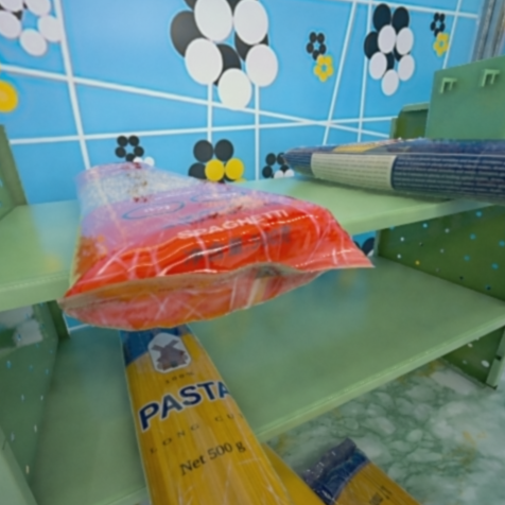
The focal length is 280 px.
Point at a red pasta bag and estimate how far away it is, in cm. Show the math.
Position in the image: (166, 219)
Edges: (76, 238), (326, 271)
Span in the image = √((326 − 76)² + (271 − 238)²) = 252 px
True span ≈ 7.7 cm
Distance from the camera = focal length × true span / span in the image = 280 × 7.7 / 252 = 8.6 cm
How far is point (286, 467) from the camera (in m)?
0.272
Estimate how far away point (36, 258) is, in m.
0.137
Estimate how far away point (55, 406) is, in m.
0.235
